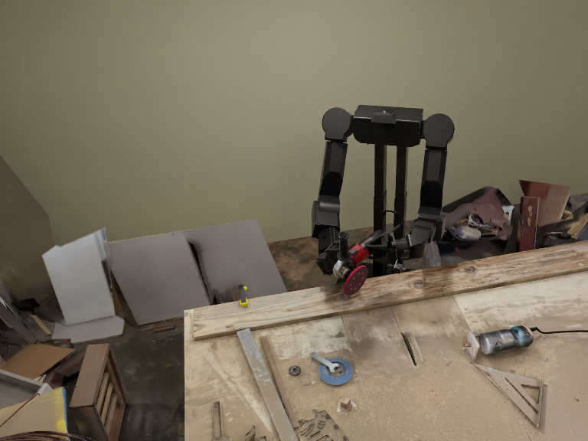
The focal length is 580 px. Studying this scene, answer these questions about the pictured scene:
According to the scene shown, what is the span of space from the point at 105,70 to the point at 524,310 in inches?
93.85

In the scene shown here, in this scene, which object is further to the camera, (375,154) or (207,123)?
(207,123)

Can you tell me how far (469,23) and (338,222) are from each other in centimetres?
166.2

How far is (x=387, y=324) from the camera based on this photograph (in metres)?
2.017

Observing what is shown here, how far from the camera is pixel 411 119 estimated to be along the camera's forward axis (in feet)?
7.295

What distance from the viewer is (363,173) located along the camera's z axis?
3.729 meters

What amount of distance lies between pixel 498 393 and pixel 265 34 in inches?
85.94

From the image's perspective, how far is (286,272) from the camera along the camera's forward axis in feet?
12.052

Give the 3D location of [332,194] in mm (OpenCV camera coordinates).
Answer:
(162, -107, 2421)

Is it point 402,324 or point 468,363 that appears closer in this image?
point 468,363

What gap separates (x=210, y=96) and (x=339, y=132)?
121.0 centimetres

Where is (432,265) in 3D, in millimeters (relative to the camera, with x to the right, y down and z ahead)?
(821, 266, 3438)

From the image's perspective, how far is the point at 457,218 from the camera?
3560 mm

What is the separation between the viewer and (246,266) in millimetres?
3394

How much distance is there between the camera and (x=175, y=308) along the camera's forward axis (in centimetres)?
337.5

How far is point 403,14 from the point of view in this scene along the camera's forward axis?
316.6 cm

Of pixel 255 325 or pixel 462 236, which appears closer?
pixel 255 325
